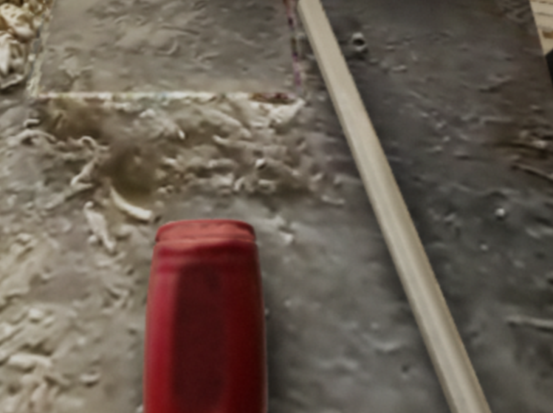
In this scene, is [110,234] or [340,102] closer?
[110,234]

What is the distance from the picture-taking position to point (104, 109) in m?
0.141

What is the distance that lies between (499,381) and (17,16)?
24.1 cm

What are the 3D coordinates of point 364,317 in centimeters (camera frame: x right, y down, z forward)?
(2.9, 3.8, 13.4)

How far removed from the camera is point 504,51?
0.178 meters

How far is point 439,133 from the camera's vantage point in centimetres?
16.0

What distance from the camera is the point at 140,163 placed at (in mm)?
137

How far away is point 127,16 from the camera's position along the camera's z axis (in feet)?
0.513

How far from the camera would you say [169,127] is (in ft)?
0.470

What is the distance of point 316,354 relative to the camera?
0.422 ft

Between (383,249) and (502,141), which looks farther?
(502,141)

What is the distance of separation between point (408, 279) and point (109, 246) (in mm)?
107

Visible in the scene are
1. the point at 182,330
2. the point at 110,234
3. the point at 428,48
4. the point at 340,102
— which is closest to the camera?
the point at 182,330

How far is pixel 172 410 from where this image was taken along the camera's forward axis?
3.75 inches

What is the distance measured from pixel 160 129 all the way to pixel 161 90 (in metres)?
0.020

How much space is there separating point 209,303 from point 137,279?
3.9 cm

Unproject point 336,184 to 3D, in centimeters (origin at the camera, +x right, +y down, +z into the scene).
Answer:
(2.2, -1.0, 14.7)
